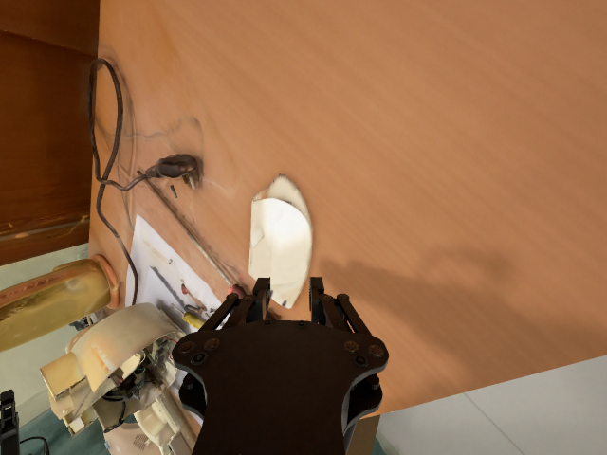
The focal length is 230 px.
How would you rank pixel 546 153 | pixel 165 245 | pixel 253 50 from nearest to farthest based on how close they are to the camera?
pixel 546 153 < pixel 253 50 < pixel 165 245

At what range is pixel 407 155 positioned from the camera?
171 millimetres

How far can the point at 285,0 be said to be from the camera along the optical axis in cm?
18.3

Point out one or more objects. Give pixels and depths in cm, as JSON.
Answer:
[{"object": "yellow container", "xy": [31, 314], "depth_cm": 45.2}, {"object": "dark brown power cord", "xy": [181, 160], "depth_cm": 27.0}, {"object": "long screwdriver", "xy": [237, 290], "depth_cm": 29.2}, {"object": "cream appliance housing", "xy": [90, 383], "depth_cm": 32.1}, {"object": "white sheet", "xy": [178, 273], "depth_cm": 38.5}]

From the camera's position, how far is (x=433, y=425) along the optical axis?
3.573 ft

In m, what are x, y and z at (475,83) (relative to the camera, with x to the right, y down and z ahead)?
(0.106, -0.088, 0.142)

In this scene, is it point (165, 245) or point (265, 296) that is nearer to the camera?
point (265, 296)

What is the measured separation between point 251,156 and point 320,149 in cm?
8.0

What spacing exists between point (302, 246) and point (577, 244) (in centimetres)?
19.2

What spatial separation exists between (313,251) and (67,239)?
0.692m

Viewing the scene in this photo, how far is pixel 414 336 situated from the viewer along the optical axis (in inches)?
8.24

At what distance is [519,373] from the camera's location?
0.575 feet

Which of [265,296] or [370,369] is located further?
[265,296]

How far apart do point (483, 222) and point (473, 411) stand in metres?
1.274

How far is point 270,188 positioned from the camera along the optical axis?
0.779 feet

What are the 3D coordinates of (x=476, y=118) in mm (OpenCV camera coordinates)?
(109, -69, 146)

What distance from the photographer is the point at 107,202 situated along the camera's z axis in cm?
45.0

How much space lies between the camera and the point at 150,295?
458mm
